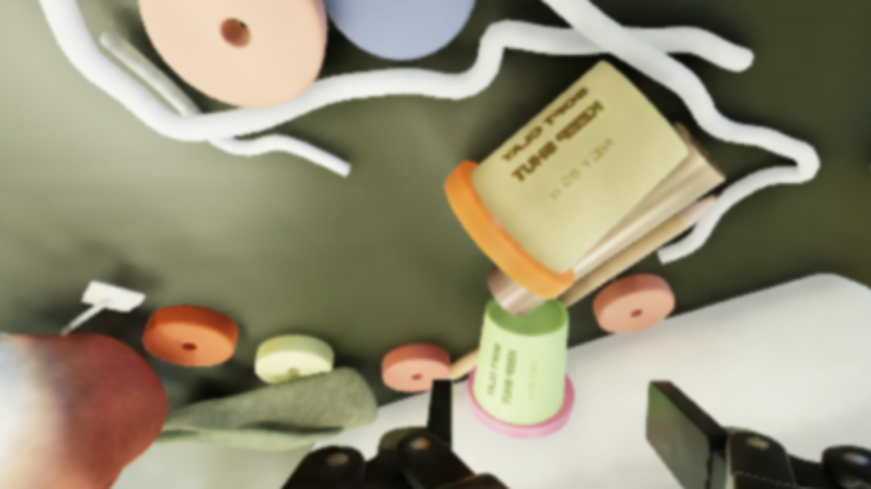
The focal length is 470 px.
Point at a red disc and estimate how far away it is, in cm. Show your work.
Position in the image: (416, 357)
Edges: (382, 367), (451, 367)
Span in pixels = 451 - 382 = 69 px
True span ≈ 3.6 cm
Depth = focal length · true span / span in pixels = 470 · 3.6 / 69 = 24.5 cm
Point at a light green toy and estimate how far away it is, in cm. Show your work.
Position in the image: (520, 395)
Edges: (478, 357), (564, 363)
Span in pixels = √((564 - 478)² + (363 - 357)²) = 86 px
True span ≈ 3.7 cm
Depth = focal length · true span / span in pixels = 470 · 3.7 / 86 = 20.2 cm
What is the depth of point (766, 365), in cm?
20.3
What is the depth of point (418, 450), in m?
0.109
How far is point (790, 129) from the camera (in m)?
0.165
